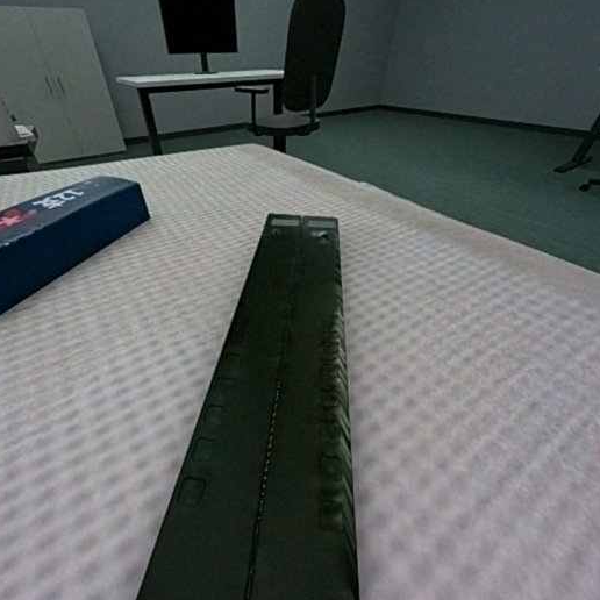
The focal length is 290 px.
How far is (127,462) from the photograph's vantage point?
116 mm

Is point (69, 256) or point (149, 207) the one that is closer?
point (69, 256)

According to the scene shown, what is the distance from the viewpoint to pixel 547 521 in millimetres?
117

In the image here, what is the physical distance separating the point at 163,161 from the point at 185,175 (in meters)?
0.09

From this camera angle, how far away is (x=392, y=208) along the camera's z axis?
1.064 feet

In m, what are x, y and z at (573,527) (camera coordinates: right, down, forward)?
(0.094, 0.079, 0.117)

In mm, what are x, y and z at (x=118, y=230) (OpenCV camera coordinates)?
(-171, -65, 247)

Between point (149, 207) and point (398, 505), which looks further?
point (149, 207)

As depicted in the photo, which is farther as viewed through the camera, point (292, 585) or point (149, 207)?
point (149, 207)

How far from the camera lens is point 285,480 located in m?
0.10

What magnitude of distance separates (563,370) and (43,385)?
0.27m

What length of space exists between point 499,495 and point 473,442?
20 mm

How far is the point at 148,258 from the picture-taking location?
0.23m

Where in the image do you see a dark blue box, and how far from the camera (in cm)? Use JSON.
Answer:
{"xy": [91, 213], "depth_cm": 21.9}

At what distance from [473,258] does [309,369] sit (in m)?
0.19

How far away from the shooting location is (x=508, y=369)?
0.17 meters

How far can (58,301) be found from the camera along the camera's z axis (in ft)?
0.60

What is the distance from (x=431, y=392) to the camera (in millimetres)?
154
